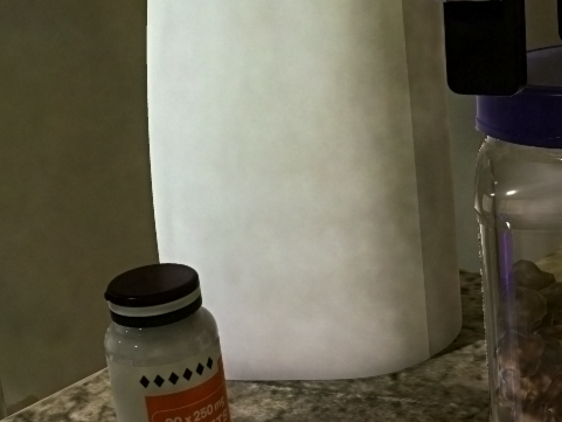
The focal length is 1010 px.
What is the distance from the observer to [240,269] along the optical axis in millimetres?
544

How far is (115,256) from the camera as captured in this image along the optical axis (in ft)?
6.751

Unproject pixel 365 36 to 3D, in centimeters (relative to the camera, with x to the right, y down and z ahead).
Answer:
(4.2, -8.7, 50.0)

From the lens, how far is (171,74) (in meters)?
0.523

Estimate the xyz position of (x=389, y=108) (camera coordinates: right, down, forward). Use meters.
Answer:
(0.056, -0.053, 0.516)

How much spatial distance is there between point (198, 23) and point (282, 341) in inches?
7.00

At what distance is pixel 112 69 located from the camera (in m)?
1.989

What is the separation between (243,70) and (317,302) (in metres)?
0.130

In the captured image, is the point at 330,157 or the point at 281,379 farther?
the point at 281,379

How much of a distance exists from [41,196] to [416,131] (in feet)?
4.853

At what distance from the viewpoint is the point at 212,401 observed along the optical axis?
441 mm

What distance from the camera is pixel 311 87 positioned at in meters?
0.507

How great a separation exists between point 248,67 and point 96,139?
151.9 centimetres

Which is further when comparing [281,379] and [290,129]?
[281,379]

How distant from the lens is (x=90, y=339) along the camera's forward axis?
2043 mm

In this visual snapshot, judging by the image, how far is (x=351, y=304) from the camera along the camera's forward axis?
21.33 inches

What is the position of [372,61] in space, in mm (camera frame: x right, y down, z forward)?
(46, -75, 505)

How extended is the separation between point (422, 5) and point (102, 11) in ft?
4.979

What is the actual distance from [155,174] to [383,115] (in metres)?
0.130

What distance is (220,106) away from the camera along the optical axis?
516mm
